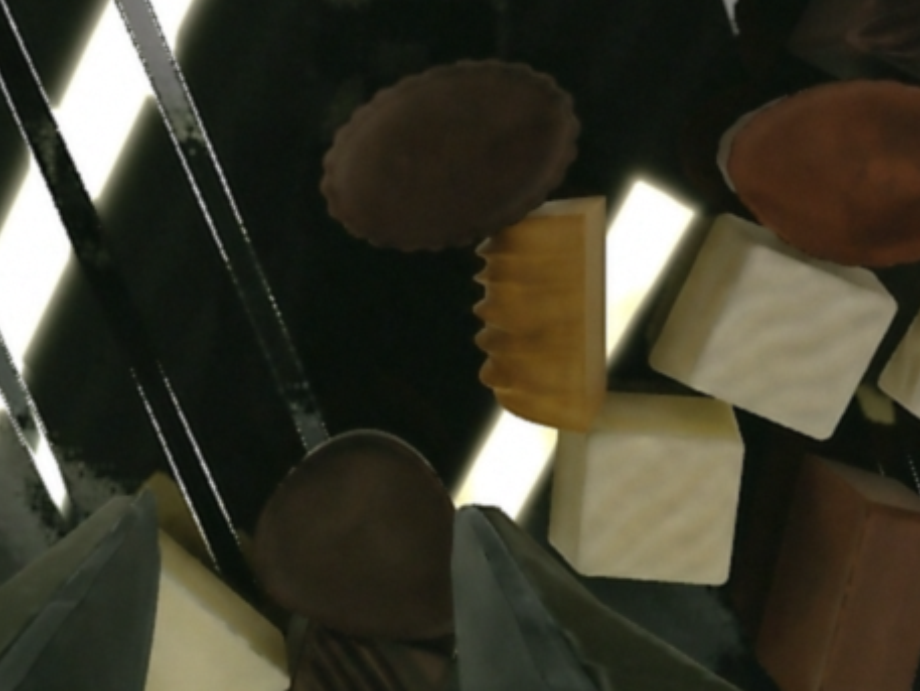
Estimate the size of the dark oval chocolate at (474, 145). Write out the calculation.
Actual span ≈ 3.7 cm
Edge pixels: (328, 202), (573, 108)
Span in the image = √((573 − 328)² + (202 − 108)²) = 262 px
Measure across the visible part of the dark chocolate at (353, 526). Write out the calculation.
Actual span ≈ 3.3 cm
Edge pixels: (352, 634), (355, 429)
Span in the image = √((355 − 352)² + (634 − 429)²) = 205 px
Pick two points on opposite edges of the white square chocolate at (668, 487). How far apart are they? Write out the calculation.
Actual span ≈ 2.8 cm
Edge pixels: (553, 479), (738, 493)
Span in the image = √((738 − 553)² + (493 − 479)²) = 186 px
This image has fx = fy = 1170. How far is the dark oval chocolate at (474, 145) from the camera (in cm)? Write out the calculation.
Depth = focal length × actual span ÷ span in the image = 1170 × 3.7 ÷ 262 = 16.5 cm
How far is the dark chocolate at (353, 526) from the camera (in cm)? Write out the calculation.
Depth = focal length × actual span ÷ span in the image = 1170 × 3.3 ÷ 205 = 18.8 cm
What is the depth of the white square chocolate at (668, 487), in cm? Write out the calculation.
Depth = focal length × actual span ÷ span in the image = 1170 × 2.8 ÷ 186 = 17.6 cm
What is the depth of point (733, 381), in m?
0.169
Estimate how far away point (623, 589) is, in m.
0.193
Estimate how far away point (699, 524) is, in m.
0.174
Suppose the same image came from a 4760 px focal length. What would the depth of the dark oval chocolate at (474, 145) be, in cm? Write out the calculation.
Depth = focal length × actual span ÷ span in the image = 4760 × 3.7 ÷ 262 = 67.2 cm
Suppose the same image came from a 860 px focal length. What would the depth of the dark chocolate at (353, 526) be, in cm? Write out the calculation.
Depth = focal length × actual span ÷ span in the image = 860 × 3.3 ÷ 205 = 13.8 cm
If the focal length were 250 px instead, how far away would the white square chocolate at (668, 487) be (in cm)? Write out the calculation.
Depth = focal length × actual span ÷ span in the image = 250 × 2.8 ÷ 186 = 3.8 cm
